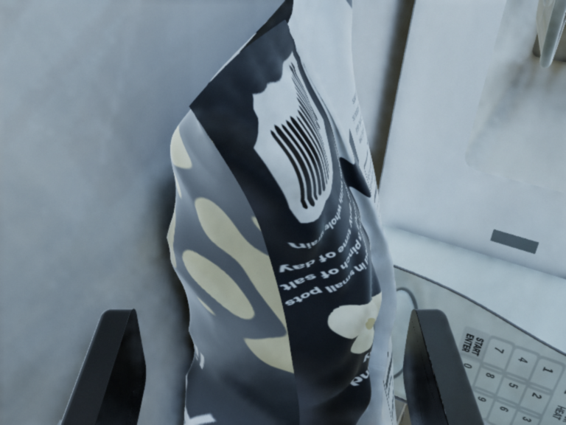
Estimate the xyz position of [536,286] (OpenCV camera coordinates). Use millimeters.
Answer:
(130, 38, 290)

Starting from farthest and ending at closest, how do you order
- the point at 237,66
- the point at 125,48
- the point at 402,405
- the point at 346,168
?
1. the point at 402,405
2. the point at 346,168
3. the point at 125,48
4. the point at 237,66

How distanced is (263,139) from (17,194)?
0.046 meters

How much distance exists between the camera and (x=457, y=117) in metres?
0.284

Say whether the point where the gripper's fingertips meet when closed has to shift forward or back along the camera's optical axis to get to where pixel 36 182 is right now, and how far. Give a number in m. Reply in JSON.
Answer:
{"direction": "back", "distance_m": 0.021}

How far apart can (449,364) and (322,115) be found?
58mm

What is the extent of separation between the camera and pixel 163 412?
0.181m

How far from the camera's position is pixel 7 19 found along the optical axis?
9.1 cm

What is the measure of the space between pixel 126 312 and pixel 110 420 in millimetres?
22

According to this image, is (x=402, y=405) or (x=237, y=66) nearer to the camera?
(x=237, y=66)

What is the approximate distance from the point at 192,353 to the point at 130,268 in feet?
0.189

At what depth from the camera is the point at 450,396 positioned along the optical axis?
9.6 cm

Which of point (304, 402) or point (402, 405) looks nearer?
point (304, 402)

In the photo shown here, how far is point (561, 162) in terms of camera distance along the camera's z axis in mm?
311

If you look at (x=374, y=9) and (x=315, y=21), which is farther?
(x=374, y=9)

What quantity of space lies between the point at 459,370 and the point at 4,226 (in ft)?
0.283

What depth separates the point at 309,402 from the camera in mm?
152

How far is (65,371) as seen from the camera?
0.427 feet

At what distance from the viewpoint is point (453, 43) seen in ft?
0.888

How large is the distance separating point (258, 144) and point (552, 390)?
0.835 feet

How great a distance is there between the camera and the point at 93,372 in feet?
0.332

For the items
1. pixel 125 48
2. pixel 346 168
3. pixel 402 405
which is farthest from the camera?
pixel 402 405

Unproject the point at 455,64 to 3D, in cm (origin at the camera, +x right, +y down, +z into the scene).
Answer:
(8.4, -7.2, 27.4)

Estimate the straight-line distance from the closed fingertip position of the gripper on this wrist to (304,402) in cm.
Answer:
3.6

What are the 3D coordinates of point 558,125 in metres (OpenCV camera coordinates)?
(0.180, -0.057, 0.369)

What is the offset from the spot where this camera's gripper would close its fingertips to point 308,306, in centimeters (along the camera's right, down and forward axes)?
(0.7, -0.4, 0.1)

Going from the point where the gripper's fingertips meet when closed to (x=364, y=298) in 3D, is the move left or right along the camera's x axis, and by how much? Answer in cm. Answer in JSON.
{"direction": "right", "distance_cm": 2.1}
